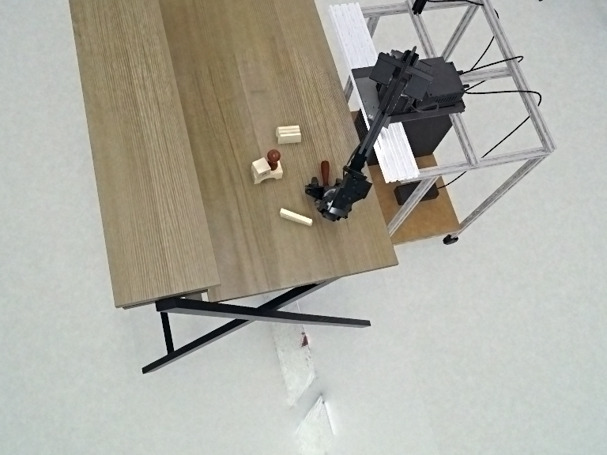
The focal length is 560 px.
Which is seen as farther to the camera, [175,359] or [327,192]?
[175,359]

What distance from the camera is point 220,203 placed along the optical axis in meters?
1.192

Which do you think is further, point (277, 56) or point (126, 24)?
point (277, 56)

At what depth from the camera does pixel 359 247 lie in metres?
1.199

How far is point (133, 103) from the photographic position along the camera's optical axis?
1099 millimetres

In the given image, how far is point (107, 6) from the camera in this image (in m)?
1.172

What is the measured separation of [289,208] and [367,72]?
417 mm

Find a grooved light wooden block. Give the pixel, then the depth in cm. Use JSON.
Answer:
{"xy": [295, 138], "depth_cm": 125.2}

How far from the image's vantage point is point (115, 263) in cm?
98.2

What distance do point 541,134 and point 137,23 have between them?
0.976 metres

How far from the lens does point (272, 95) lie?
1.306 meters

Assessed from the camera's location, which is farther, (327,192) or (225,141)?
(225,141)

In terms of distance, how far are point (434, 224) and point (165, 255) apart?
109.5 centimetres

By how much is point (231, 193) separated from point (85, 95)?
345mm

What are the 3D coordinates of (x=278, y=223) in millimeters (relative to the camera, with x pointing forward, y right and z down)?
(1194, -53, -9)

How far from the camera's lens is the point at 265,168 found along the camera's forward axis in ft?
3.839

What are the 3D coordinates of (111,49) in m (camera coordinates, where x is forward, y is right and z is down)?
(1.136, -0.388, -0.359)

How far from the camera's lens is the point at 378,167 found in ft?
6.259
